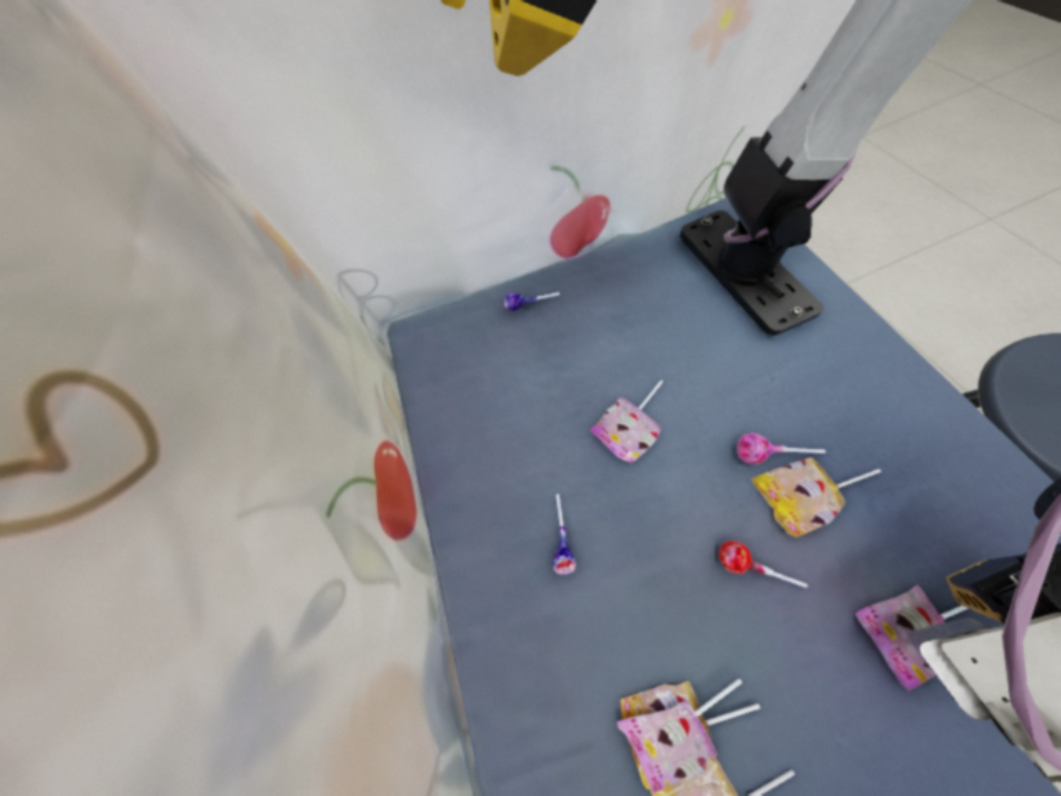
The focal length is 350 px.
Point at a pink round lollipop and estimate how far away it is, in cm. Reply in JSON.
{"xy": [763, 449], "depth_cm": 34.3}
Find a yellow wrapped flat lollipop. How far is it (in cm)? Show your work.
Location: (681, 694)
Edge pixels: (621, 704), (696, 695)
Span in the image = sqrt((696 - 621)^2 + (704 - 695)^2) = 76 px
Actual span: about 6.3 cm
Depth = focal length * actual span / span in the image = 350 * 6.3 / 76 = 29.0 cm
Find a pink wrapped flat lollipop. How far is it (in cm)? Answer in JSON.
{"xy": [666, 755], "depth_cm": 27.4}
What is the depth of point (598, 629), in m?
0.33
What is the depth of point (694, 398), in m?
0.40
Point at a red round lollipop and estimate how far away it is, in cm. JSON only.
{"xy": [730, 550], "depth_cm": 31.7}
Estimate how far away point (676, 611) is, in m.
0.33
